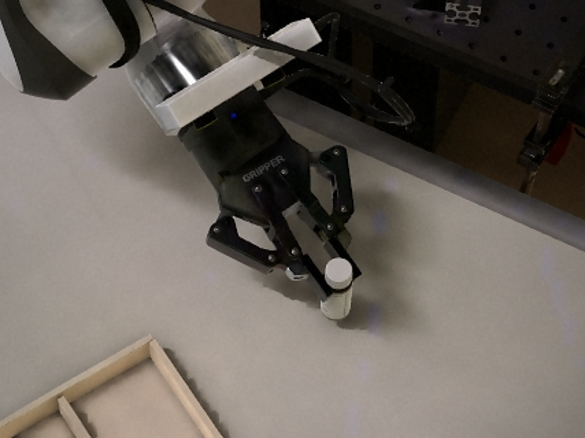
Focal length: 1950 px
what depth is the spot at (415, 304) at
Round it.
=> The distance from the camera to the spot at (415, 304) is 5 feet.
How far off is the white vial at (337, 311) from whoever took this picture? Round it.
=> In this image, the depth of the white vial at (337, 311) is roughly 5 feet.
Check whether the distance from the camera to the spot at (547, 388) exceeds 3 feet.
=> yes
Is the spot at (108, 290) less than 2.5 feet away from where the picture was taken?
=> no
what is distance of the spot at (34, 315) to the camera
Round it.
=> Looking through the camera, the spot at (34, 315) is about 5 feet away.
